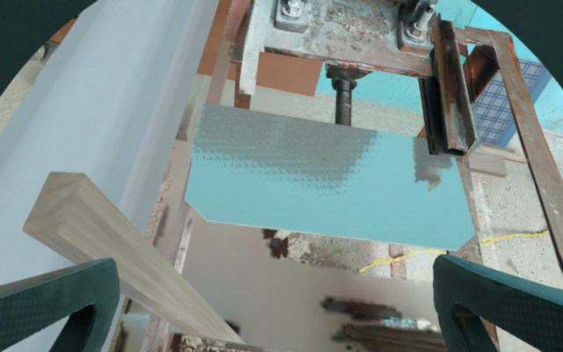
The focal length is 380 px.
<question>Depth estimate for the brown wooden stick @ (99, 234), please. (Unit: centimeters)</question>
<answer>about 21.0 centimeters</answer>
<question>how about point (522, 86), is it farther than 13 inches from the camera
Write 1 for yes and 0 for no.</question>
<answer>1</answer>
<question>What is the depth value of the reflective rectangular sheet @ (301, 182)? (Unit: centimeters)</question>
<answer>about 47.6 centimeters</answer>
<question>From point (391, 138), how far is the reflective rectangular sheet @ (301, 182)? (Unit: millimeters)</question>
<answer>about 165 millimeters</answer>
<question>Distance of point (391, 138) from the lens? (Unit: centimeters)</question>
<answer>about 54.8 centimeters</answer>
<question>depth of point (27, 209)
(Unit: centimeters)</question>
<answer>about 26.7 centimeters</answer>
